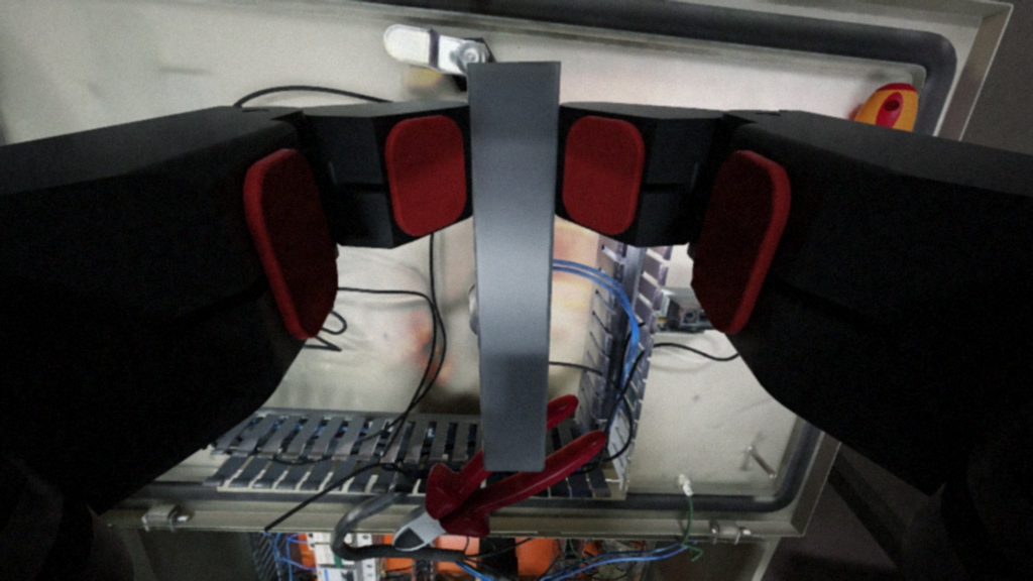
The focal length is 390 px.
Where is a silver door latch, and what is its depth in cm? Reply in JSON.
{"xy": [444, 54], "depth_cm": 20.4}
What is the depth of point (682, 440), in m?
0.310
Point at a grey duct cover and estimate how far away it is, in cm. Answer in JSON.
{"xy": [531, 133], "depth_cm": 13.4}
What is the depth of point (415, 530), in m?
0.244
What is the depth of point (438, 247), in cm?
25.3
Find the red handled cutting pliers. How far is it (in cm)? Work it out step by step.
Pixel: (447, 488)
Edge pixels: (399, 521), (597, 453)
Size in the image = sqrt((597 - 399)^2 + (521 - 453)^2) = 209 px
True size: about 13.5 cm
Depth = focal length * true size / size in the image = 390 * 13.5 / 209 = 25.2 cm
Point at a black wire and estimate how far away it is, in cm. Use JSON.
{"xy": [293, 88], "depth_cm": 21.6}
